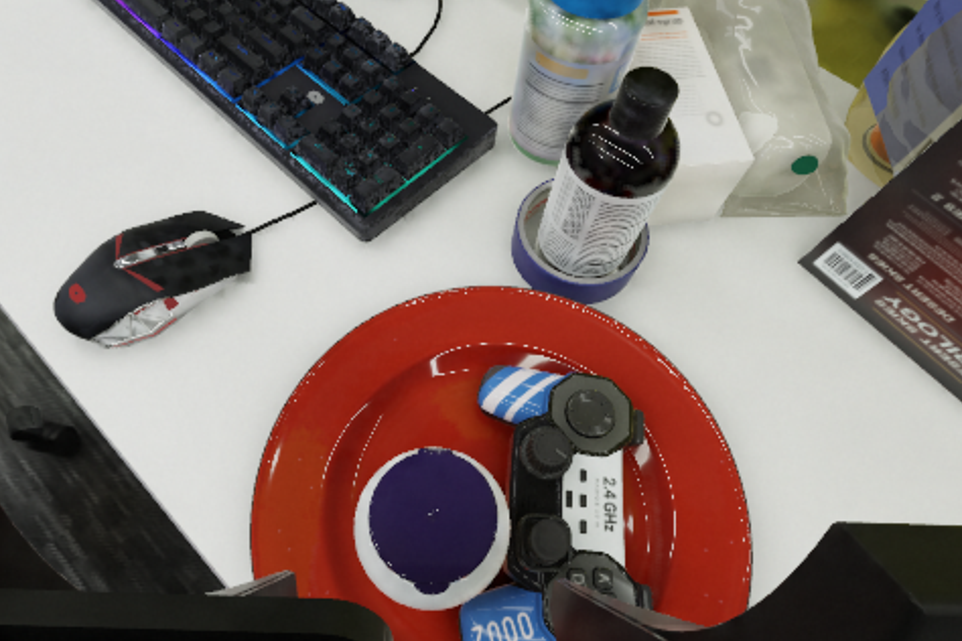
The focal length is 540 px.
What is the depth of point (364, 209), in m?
0.35
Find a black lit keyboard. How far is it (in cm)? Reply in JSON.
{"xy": [295, 69], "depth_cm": 40.3}
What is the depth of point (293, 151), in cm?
37.3
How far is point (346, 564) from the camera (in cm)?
28.1
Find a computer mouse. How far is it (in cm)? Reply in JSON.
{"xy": [153, 287], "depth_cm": 31.6}
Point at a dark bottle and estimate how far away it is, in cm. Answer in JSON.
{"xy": [615, 195], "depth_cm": 27.3}
